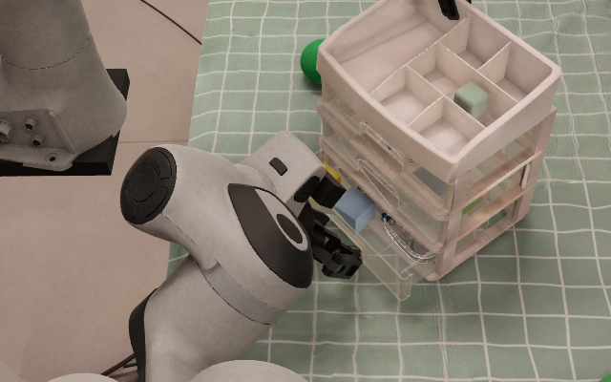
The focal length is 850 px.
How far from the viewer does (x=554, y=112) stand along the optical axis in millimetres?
884

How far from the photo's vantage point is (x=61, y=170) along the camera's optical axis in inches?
42.41

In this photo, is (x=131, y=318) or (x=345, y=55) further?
(x=345, y=55)

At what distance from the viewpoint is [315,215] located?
99.0cm

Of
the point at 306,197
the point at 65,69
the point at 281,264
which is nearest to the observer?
the point at 281,264

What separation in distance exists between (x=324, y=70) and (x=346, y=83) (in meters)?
0.042

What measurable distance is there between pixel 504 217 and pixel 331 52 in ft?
0.975

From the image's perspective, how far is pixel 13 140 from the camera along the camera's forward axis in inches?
42.85

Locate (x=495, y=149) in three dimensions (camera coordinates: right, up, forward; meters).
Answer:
(0.190, 0.042, 0.850)

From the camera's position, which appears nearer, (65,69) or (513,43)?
(513,43)

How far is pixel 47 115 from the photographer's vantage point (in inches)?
40.72

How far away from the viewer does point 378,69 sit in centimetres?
92.6

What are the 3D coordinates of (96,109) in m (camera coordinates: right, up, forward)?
(-0.265, 0.104, 1.073)

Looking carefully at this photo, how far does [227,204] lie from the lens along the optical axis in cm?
71.0

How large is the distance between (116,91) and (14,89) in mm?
142

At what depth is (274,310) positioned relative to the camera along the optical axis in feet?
2.316

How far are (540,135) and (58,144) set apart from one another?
23.32 inches
